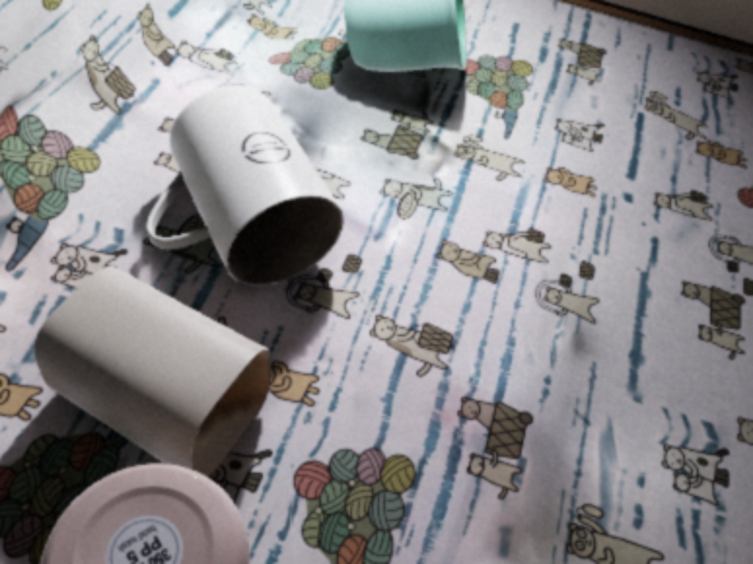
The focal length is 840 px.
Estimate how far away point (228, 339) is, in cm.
44.0
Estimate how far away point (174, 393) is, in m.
0.41
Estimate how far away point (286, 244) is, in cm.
56.8
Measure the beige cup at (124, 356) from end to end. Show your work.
Real size ≈ 12.6 cm
Edge pixels: (48, 316), (250, 424)
Size in the image = √((250 - 48)² + (424 - 316)²) = 229 px
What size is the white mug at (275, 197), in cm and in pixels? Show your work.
Real size ≈ 12.4 cm
Edge pixels: (171, 153), (342, 225)
Size in the image = √((342 - 171)² + (225 - 153)²) = 186 px
